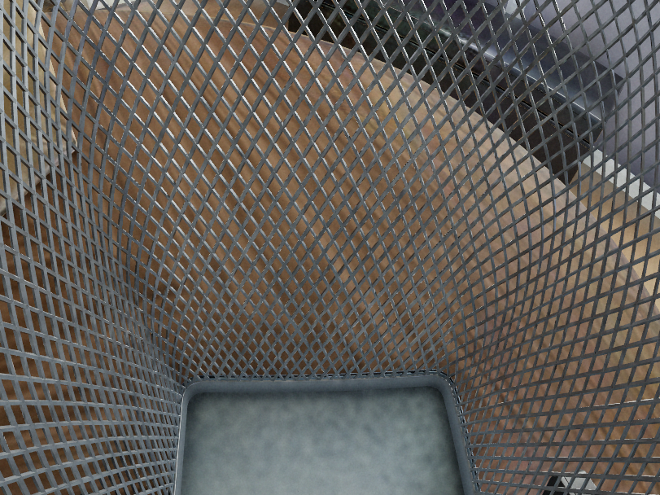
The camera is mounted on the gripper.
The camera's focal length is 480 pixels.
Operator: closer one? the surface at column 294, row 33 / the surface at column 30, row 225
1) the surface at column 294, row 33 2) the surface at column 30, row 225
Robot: 2)
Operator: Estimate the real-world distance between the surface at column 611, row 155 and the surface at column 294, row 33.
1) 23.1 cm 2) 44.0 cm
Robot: 1)
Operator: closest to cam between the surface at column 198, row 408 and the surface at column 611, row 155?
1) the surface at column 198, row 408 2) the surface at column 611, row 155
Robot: 2)
